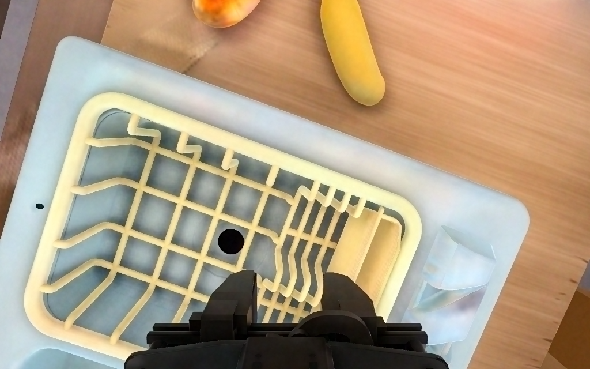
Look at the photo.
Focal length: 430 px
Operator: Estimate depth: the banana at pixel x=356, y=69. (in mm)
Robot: I'd estimate 272 mm.
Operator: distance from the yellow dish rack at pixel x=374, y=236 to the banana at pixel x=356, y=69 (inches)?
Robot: Estimated: 4.2 in.
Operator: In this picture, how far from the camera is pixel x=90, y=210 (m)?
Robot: Roughly 0.251 m.
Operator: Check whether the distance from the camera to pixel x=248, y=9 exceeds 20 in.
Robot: Nope.
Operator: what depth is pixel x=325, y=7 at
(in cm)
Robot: 27.4 cm, roughly.
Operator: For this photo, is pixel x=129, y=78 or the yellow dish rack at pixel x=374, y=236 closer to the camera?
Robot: Pixel x=129, y=78, I think.
